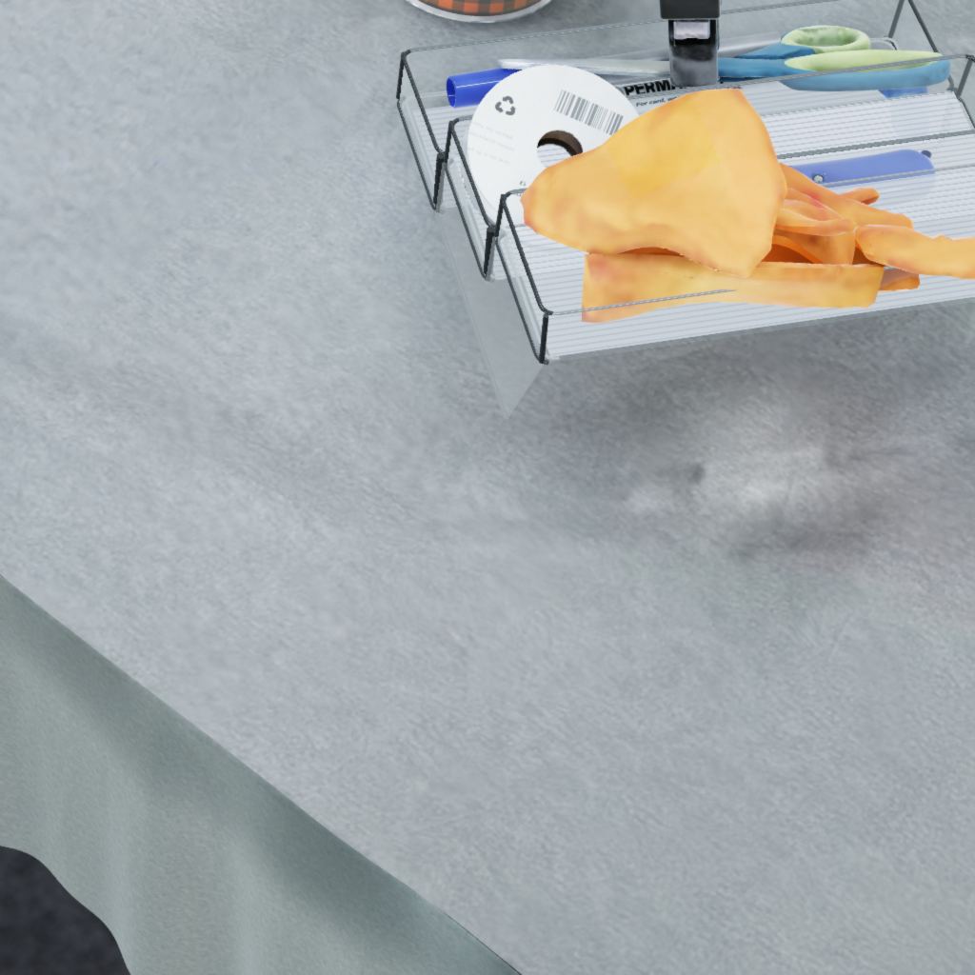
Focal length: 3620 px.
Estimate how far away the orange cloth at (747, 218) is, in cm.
157.6
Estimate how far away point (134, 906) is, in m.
1.630
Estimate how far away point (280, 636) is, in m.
1.511
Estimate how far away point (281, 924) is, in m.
1.543
